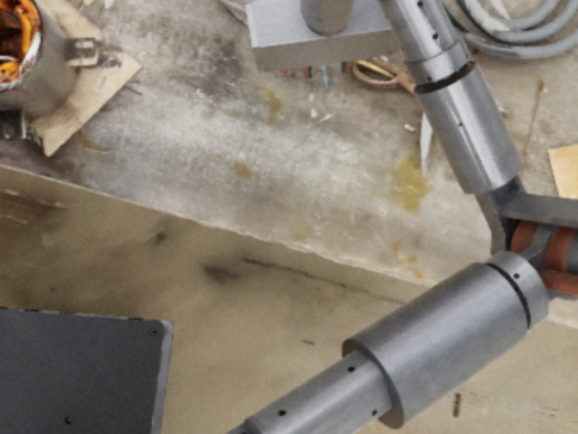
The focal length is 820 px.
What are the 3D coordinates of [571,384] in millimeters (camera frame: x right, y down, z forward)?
(648, 386, 1813)

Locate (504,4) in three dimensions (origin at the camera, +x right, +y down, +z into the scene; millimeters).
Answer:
(258, -255, 945)

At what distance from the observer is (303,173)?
93.1 cm

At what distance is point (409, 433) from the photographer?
181.6 centimetres

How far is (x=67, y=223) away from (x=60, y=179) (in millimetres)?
982

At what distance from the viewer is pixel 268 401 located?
1.835 metres

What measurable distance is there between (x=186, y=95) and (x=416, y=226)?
0.298m

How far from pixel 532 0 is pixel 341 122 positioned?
0.277 metres

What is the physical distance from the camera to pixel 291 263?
6.122 ft

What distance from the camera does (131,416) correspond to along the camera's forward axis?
1.467 metres

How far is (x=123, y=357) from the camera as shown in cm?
147.9

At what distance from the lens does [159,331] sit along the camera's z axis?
1481 millimetres

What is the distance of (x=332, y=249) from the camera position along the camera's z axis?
3.020 feet

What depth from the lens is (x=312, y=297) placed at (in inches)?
73.06

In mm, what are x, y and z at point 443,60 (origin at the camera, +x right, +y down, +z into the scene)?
(121, -123, 626)
